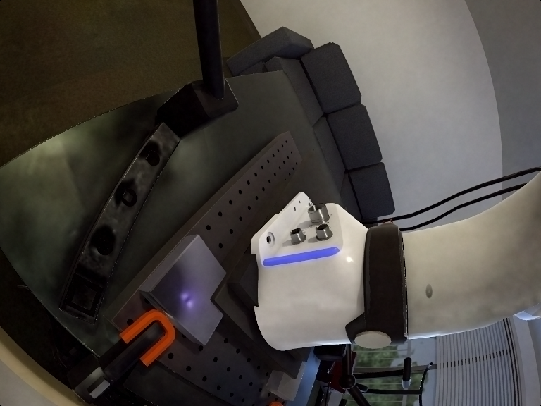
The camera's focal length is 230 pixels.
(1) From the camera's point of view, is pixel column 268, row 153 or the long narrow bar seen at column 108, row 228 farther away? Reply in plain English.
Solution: Pixel column 268, row 153 sits farther back.
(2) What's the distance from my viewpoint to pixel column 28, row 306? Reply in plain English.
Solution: Estimated at 16 inches.
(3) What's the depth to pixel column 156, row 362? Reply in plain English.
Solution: Somewhere near 6 inches.
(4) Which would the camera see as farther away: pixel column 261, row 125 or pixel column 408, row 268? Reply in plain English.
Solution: I'd go with pixel column 261, row 125.
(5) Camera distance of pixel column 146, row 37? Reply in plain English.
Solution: 40 inches from the camera.
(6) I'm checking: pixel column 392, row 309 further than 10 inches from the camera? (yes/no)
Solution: No
